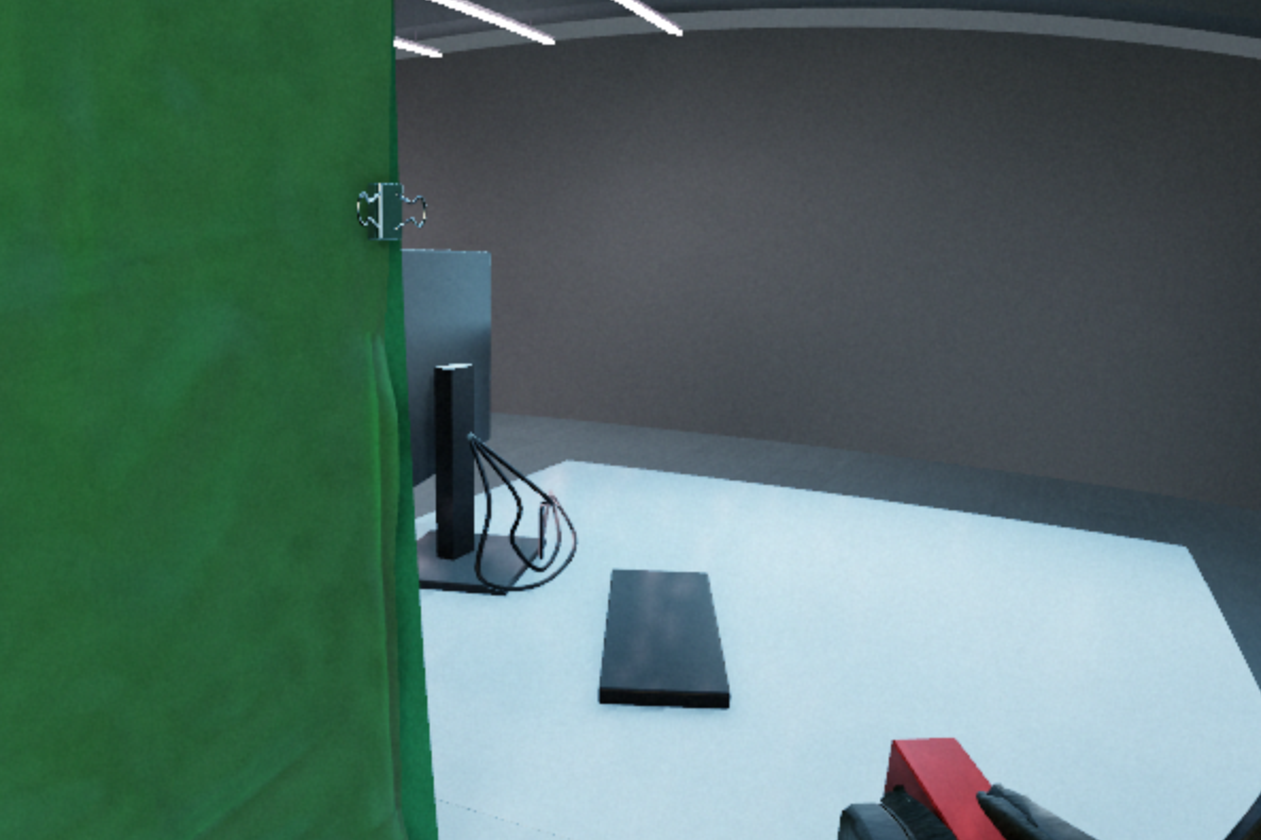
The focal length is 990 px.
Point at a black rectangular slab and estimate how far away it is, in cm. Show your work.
Location: (639, 651)
Opposite edges: (604, 636), (720, 641)
Apparent size = √((720 − 604)² + (641 − 636)²) = 116 px
Actual size ≈ 13.8 cm
Distance from the camera = focal length × actual size / apparent size = 990 × 13.8 / 116 = 117.8 cm
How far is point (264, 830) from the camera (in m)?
0.51
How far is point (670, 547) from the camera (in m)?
1.60
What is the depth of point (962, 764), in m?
0.12
